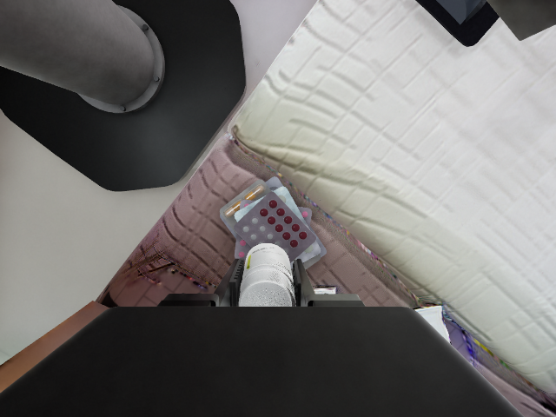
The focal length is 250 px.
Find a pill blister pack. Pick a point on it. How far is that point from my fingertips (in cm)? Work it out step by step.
Where the fingertips would meet: at (267, 273), depth ≈ 18.8 cm
Pill blister pack: at (254, 225), depth ≈ 23.0 cm
Ahead = object depth - fingertip depth = 23.0 - 18.8 = 4.2 cm
Right of the fingertips ≈ -1.4 cm
Down from the fingertips ≈ -3.4 cm
Total distance = sqrt(ahead^2 + right^2 + down^2) = sqrt(4.2^2 + (-1.4)^2 + (-3.4)^2) = 5.6 cm
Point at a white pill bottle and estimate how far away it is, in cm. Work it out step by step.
Pixel: (269, 253)
Edge pixels: (246, 260), (290, 262)
Size in the image = sqrt((290 - 246)^2 + (262 - 260)^2) = 44 px
True size ≈ 3.4 cm
Depth = focal length * true size / size in the image = 250 * 3.4 / 44 = 19.3 cm
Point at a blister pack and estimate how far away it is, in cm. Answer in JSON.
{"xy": [292, 206], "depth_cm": 23.3}
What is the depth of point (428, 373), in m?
0.07
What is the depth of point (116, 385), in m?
0.07
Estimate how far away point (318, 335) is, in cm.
8.7
